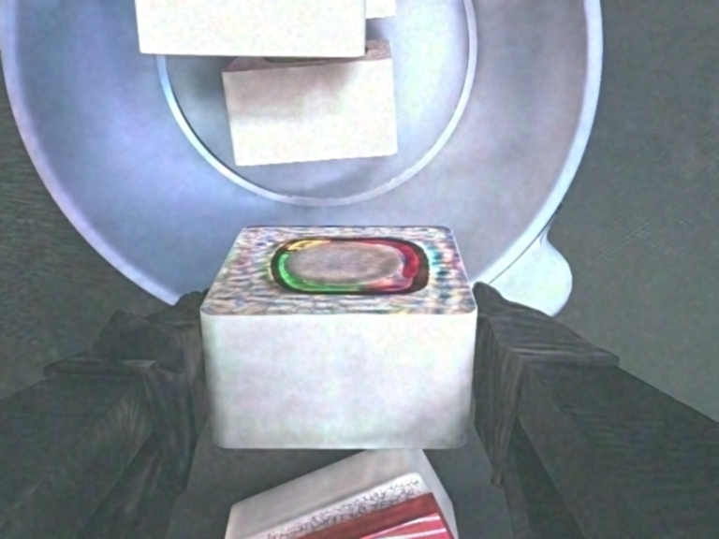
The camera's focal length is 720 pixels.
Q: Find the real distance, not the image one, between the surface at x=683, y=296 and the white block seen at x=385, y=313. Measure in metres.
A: My estimate is 0.163 metres.
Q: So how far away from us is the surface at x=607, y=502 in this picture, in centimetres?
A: I'd estimate 6.3 centimetres.
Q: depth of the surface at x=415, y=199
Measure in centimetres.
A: Looks like 19.6 centimetres.
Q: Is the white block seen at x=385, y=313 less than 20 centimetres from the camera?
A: Yep.
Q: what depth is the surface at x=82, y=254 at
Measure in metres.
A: I'd estimate 0.218 metres.
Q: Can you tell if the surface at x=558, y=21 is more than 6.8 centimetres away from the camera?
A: Yep.
